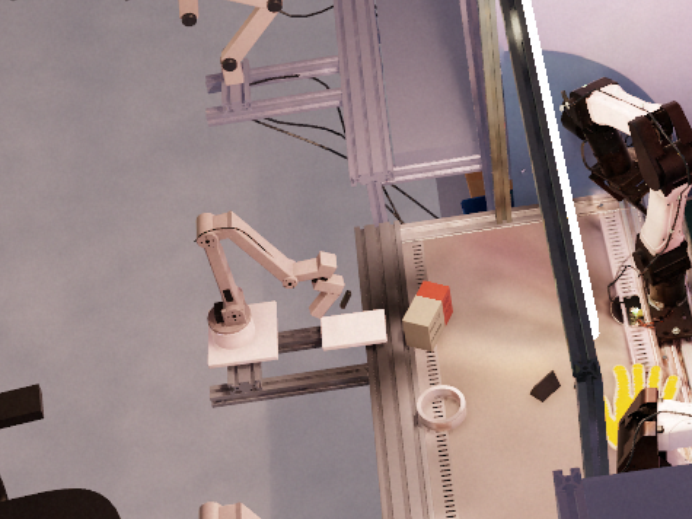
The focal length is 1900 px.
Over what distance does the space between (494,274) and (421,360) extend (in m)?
0.245

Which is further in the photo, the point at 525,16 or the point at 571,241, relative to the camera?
the point at 525,16

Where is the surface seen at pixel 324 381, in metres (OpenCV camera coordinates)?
(-0.040, 0.224, 3.499)

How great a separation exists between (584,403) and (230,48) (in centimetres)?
195.1

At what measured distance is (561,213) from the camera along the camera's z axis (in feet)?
7.729

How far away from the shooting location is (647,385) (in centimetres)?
337.3

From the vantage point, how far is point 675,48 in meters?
3.495

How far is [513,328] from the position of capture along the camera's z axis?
352.0 centimetres

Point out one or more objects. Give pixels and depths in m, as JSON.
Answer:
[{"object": "small carton", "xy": [430, 306], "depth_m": 3.490}]

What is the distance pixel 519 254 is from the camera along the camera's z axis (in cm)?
364.9

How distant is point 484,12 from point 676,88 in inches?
17.36

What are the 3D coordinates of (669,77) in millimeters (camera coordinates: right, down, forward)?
(600, -337, 3543)

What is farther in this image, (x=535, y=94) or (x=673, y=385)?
(x=673, y=385)

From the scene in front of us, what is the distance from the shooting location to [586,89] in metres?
3.375

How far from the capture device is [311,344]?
3.591 m

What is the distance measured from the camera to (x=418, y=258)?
369.2 cm

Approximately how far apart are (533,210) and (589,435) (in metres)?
1.488

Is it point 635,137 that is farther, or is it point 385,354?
point 385,354
